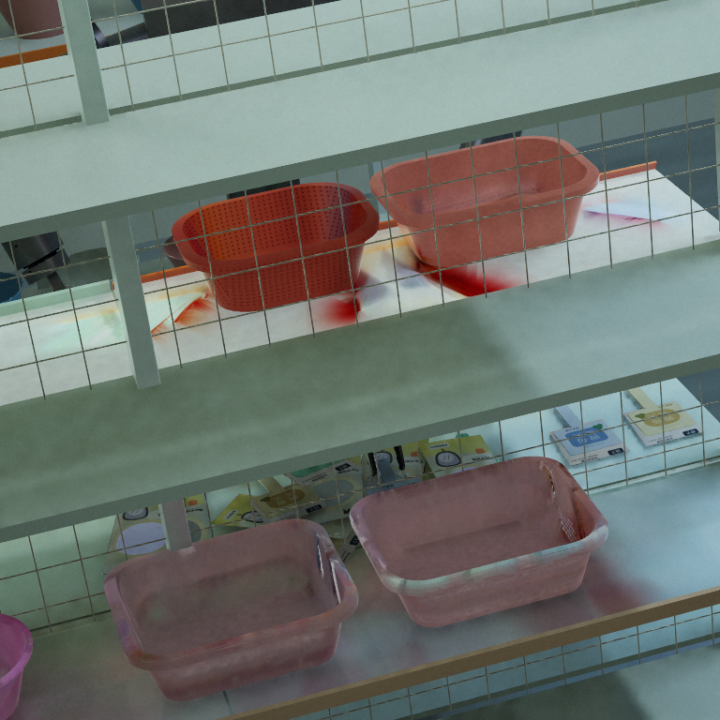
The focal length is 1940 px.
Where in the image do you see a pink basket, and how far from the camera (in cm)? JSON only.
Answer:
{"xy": [274, 577], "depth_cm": 282.7}

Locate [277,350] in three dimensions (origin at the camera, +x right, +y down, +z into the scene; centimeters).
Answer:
(-11.6, -1.4, 272.4)

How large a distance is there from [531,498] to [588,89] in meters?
0.75

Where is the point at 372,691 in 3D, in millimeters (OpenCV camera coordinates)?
(17, 446, 2618)

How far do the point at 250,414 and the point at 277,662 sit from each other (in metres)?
0.34

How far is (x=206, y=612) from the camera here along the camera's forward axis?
279.2 centimetres

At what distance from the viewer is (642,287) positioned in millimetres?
2758

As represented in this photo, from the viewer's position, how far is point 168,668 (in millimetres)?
2552

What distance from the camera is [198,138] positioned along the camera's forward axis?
7.882 feet

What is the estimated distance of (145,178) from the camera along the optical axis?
230.0 cm

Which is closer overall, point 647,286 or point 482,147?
point 647,286

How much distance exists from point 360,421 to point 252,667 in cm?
38.4

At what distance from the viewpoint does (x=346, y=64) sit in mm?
2605

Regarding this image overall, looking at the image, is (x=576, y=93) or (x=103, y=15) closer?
(x=576, y=93)

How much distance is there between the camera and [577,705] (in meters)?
3.05

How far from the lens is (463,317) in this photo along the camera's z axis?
274.3cm

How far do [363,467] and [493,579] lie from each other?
489 millimetres

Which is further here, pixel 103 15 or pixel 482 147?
pixel 103 15
